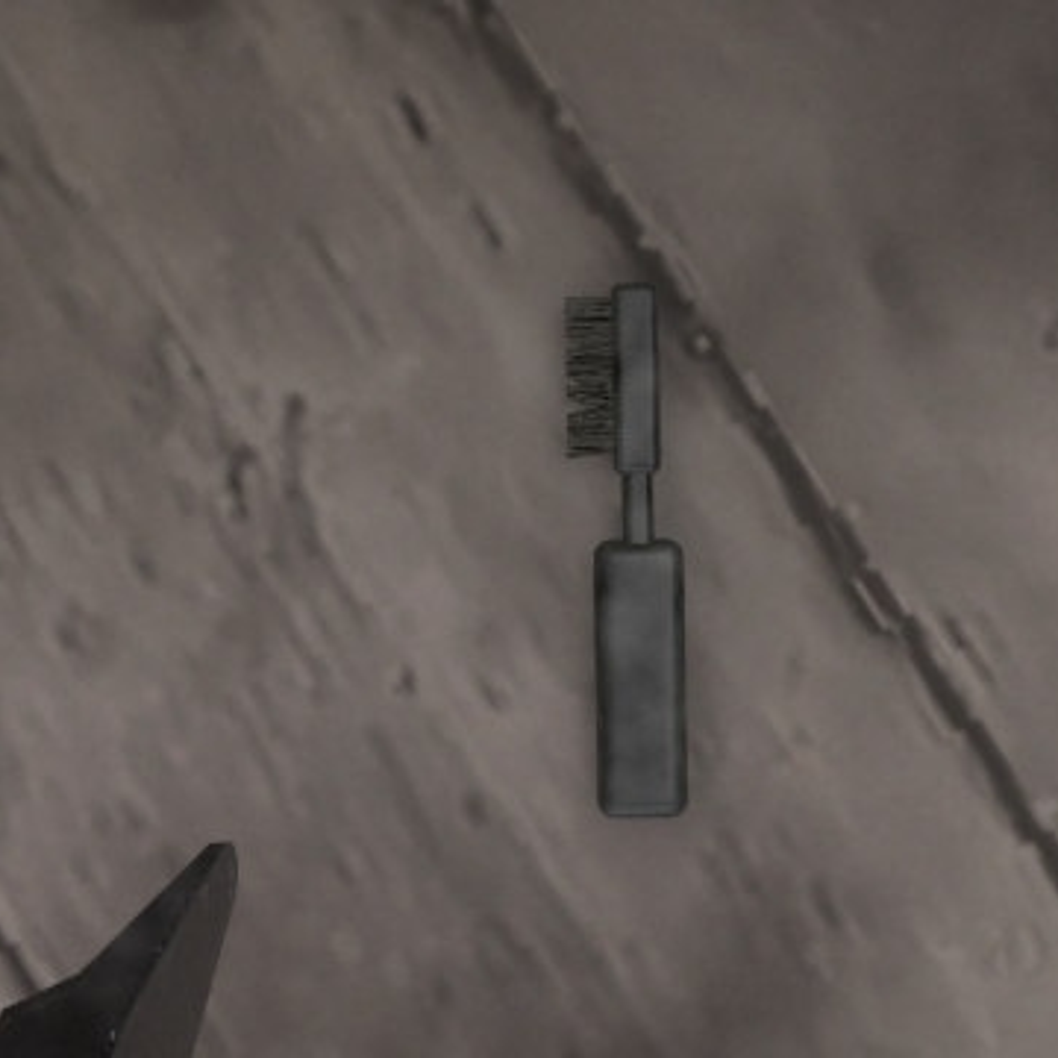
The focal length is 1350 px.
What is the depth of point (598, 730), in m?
0.251
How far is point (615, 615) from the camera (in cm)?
25.0
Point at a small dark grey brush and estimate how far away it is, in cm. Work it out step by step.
Location: (630, 589)
Endpoints: (608, 297), (652, 816)
Size in pixels = √((652 − 608)² + (816 − 297)²) = 521 px
Actual size ≈ 9.7 cm
Depth = focal length × actual size ÷ size in pixels = 1350 × 9.7 ÷ 521 = 25.1 cm
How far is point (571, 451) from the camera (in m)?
0.256
